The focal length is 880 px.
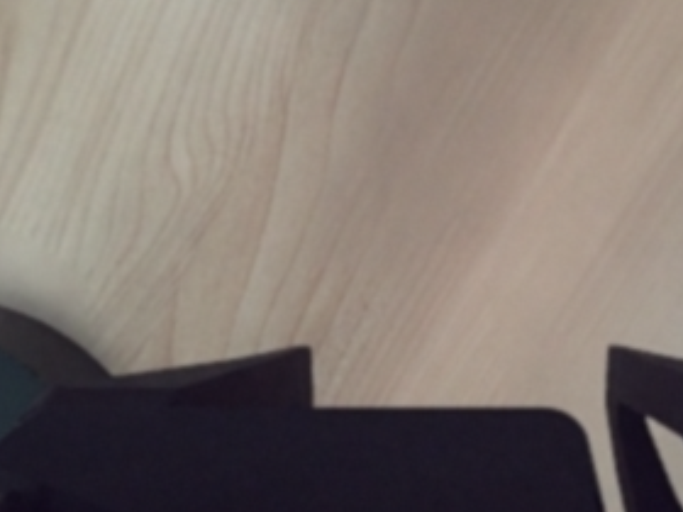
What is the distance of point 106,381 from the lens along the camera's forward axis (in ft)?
0.412

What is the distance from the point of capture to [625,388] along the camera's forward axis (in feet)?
0.530

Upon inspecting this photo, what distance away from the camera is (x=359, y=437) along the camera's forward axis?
10.6 cm

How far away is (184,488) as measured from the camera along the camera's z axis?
0.339 feet

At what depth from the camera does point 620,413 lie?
6.70 inches

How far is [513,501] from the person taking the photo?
0.090m
